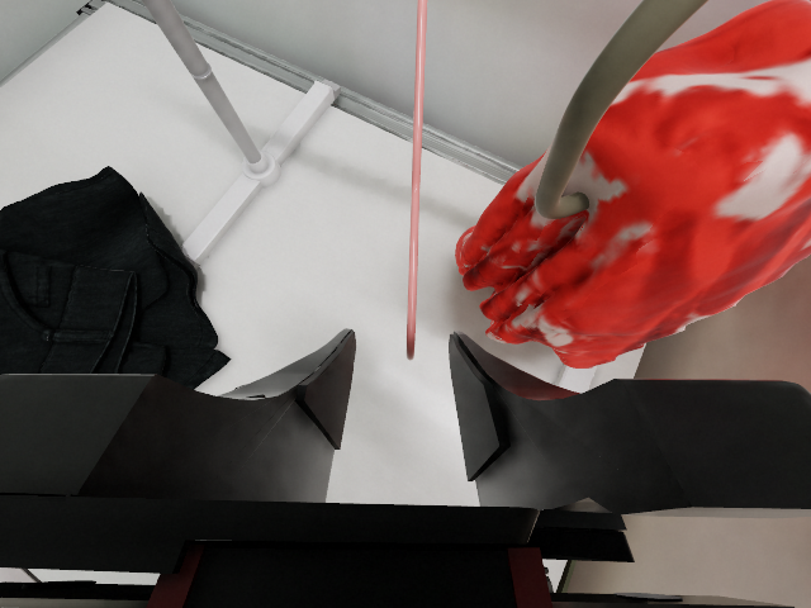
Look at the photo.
how far left-right is the pink hanger at (422, 52) relative to the hand
0.007 m to the right
I need to center on pixel (450, 310). Shift left or right?
a. left
b. right
b
Gripper needs to go left or right to reach pixel (371, 261)?
a. right
b. left
b
Compute the distance from the fingertips to pixel (697, 38).
a. 0.324 m
b. 0.149 m
b
How far ahead, along the approach direction, is the pink hanger at (422, 52) from the gripper fingers?
a. 0.254 m
b. 0.089 m
c. 0.052 m
d. 0.150 m
c
